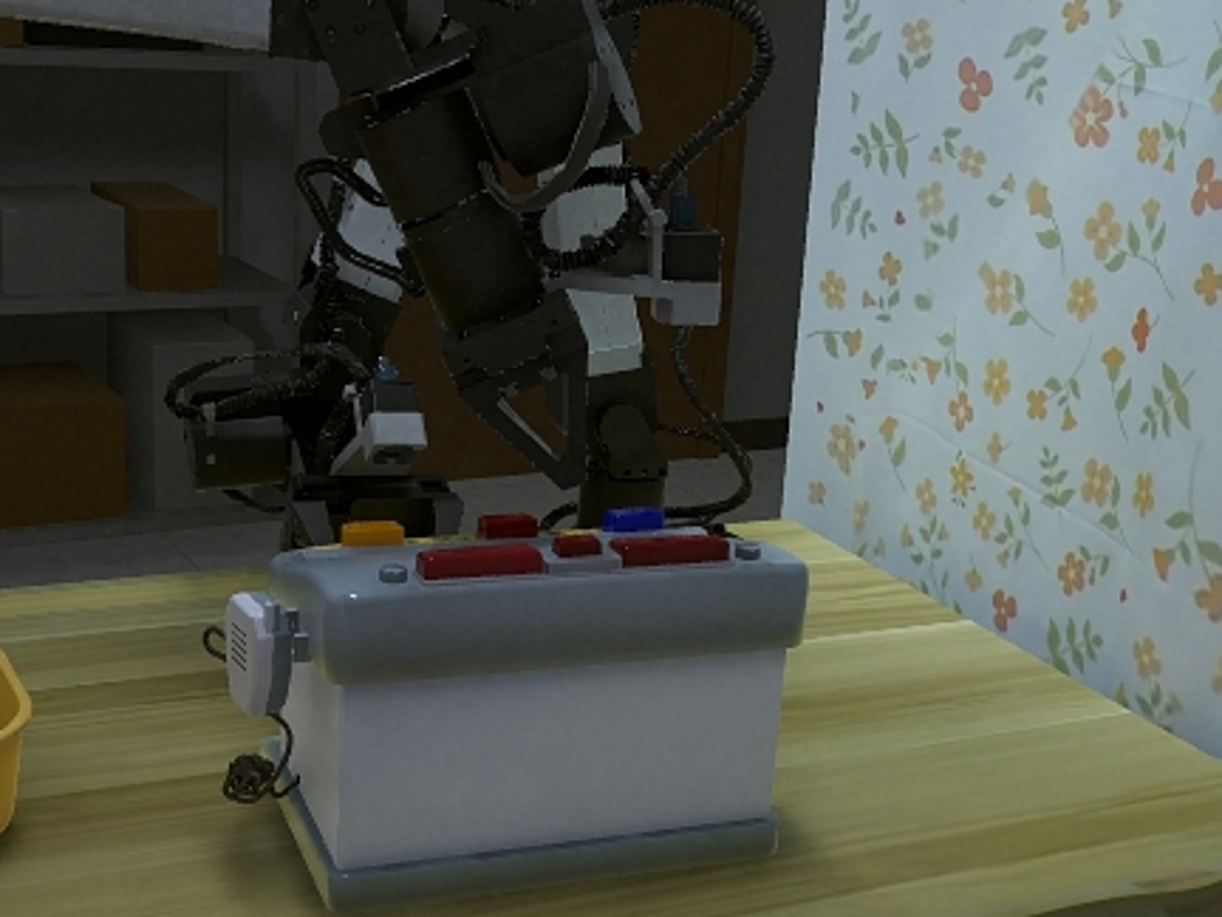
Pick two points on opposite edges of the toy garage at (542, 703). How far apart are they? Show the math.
Real size ≈ 18.3 cm
Edges: (532, 518), (552, 885)
Apparent size = √((552 - 532)² + (885 - 518)²) = 368 px
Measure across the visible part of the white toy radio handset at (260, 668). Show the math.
Real size ≈ 5.6 cm
Edges: (260, 592), (260, 716)
Apparent size = 716 - 592 = 124 px
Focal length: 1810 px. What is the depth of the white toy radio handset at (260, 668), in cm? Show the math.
Depth = focal length · real size / apparent size = 1810 · 5.6 / 124 = 81.7 cm
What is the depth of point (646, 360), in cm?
125.4
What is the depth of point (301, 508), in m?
1.109
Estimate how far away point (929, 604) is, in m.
1.280
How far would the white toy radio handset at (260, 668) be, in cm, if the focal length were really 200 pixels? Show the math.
Depth = focal length · real size / apparent size = 200 · 5.6 / 124 = 9.0 cm
